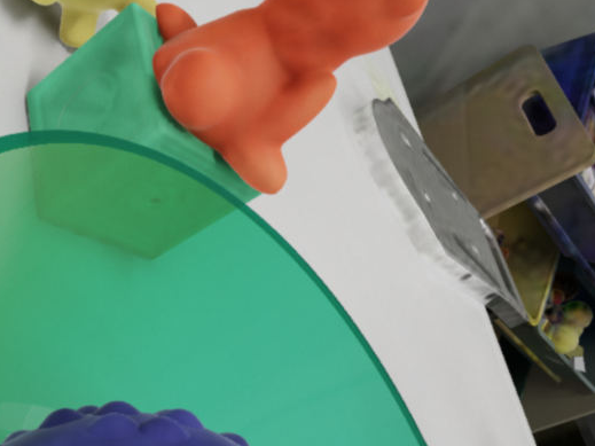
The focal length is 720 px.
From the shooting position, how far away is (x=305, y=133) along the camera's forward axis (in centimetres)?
49.9

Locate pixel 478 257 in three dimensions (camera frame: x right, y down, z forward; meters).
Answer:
(0.163, 0.032, 0.689)

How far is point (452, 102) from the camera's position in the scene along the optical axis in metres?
1.33

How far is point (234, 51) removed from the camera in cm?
20.8

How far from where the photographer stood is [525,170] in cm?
117.1

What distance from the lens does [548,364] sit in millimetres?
1743

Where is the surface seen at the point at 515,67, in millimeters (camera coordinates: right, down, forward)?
(360, -262, 1290)

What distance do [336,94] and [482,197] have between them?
0.63 metres

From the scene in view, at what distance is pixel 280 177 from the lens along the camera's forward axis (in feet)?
0.71

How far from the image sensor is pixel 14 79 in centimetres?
24.5

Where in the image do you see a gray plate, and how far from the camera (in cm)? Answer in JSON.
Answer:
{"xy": [400, 158], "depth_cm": 61.6}

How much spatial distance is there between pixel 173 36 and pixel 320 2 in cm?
5.3

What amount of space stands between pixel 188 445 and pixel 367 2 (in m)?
0.13

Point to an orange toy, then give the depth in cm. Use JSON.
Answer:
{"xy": [268, 84], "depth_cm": 21.2}

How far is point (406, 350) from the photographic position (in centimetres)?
45.7
